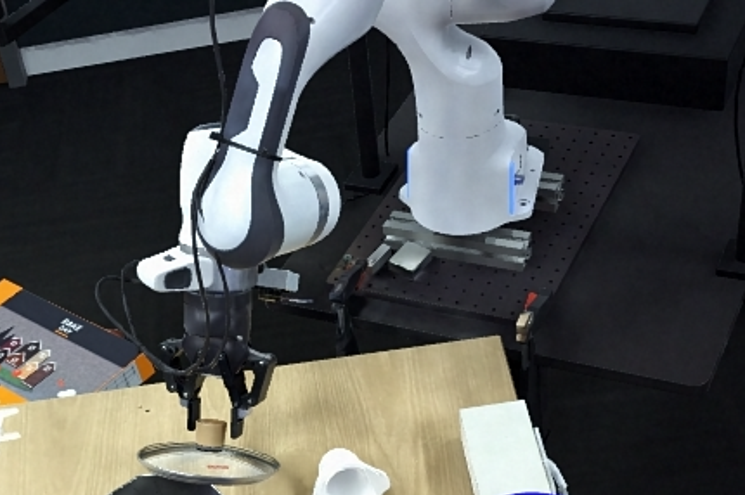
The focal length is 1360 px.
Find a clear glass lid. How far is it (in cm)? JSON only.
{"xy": [210, 468], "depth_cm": 152.7}
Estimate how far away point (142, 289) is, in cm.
318.6
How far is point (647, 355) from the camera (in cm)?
170.0
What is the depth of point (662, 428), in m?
2.586
